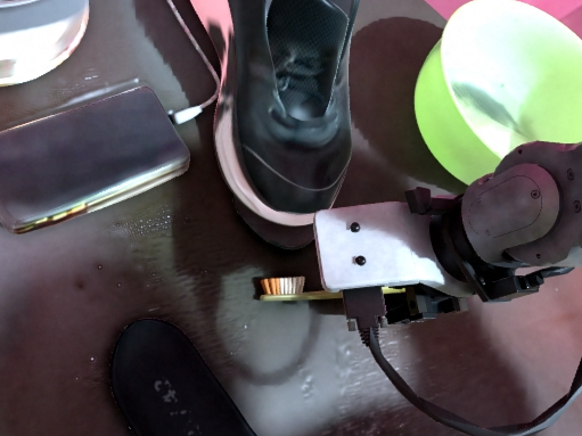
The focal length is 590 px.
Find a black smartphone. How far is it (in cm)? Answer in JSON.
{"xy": [52, 150], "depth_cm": 42.7}
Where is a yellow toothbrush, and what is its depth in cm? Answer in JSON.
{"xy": [294, 286], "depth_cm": 43.8}
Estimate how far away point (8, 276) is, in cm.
39.3
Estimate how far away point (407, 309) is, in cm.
38.8
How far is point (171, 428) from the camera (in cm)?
38.1
